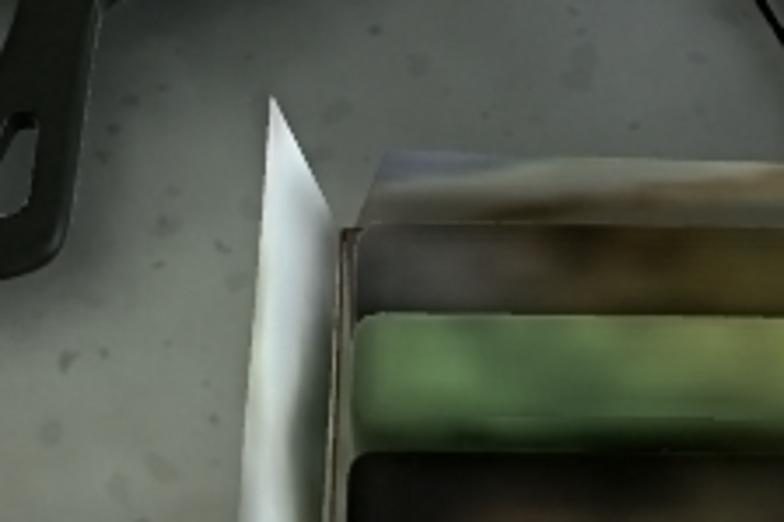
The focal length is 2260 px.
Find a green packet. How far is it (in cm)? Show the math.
Pixel: (393, 380)
Edge pixels: (738, 319), (738, 451)
Size in the image = 451 - 319 = 132 px
Actual size ≈ 1.4 cm
Distance = focal length × actual size / size in the image = 2260 × 1.4 / 132 = 24.0 cm
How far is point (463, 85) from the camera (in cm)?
38.6
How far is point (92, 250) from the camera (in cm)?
36.9
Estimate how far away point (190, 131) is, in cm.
38.0
